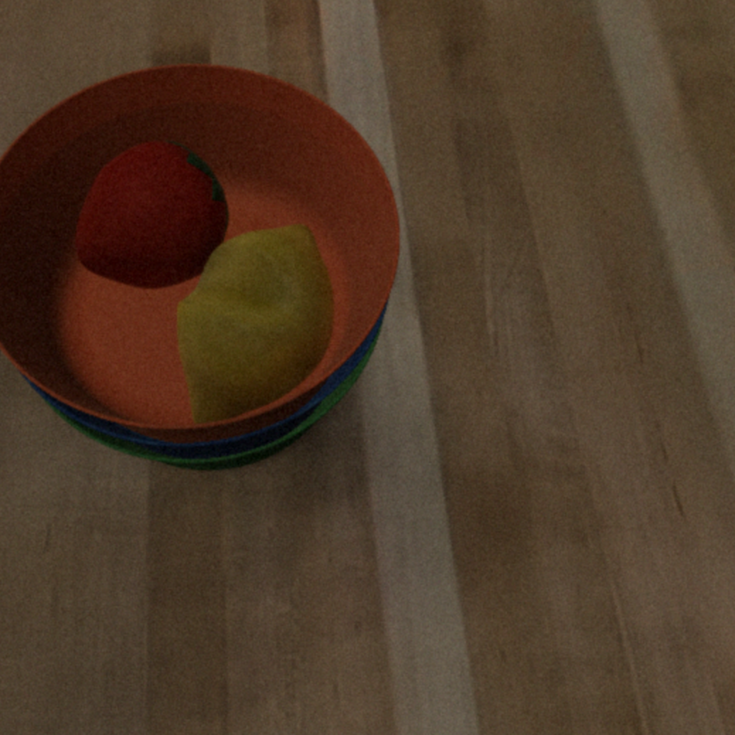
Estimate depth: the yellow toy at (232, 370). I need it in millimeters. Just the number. 191
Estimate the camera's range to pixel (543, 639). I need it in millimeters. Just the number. 237
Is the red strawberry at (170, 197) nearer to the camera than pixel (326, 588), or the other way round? red strawberry at (170, 197)
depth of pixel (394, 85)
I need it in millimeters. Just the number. 328
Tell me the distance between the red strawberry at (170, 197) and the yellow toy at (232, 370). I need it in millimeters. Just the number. 56
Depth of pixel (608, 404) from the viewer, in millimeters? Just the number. 274
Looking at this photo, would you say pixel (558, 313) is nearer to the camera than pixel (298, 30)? yes
